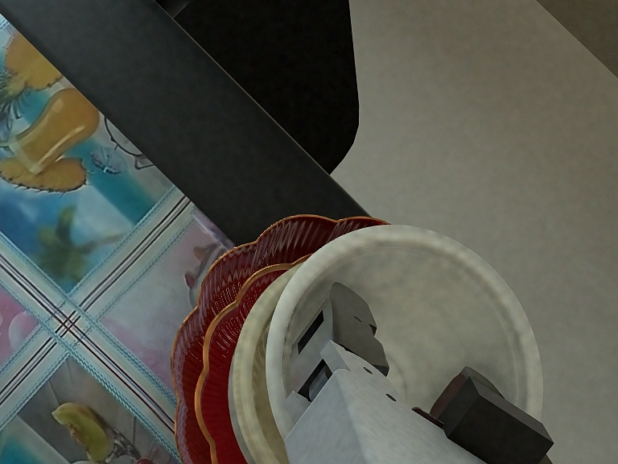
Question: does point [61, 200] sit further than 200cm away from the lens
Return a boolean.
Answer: false

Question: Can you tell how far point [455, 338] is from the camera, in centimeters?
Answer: around 99.4cm

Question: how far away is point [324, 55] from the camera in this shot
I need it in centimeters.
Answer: around 162.4cm

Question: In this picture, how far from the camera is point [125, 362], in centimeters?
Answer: around 101.4cm

